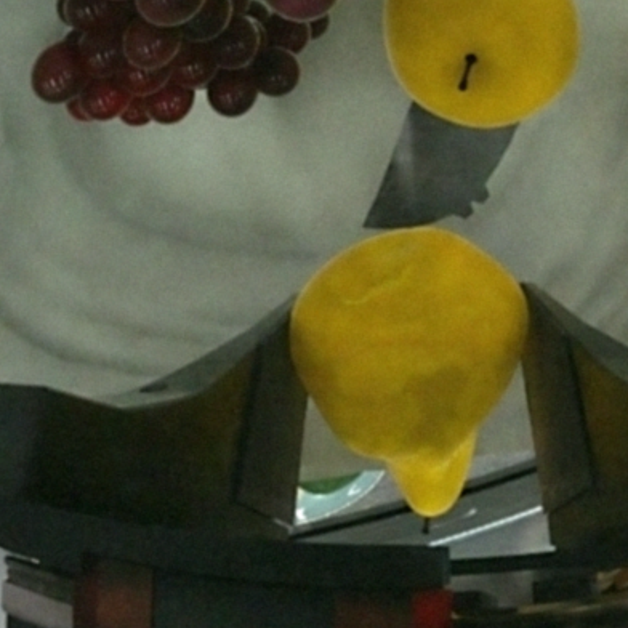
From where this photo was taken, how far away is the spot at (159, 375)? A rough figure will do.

19 cm

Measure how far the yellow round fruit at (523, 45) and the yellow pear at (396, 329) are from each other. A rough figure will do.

10 cm

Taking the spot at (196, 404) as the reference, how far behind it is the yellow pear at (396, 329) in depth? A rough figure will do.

3 cm

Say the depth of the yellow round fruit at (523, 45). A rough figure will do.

13 cm

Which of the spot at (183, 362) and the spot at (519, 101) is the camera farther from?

the spot at (183, 362)

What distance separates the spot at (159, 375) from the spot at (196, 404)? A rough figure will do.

12 cm

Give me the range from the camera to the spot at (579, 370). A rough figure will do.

9 cm

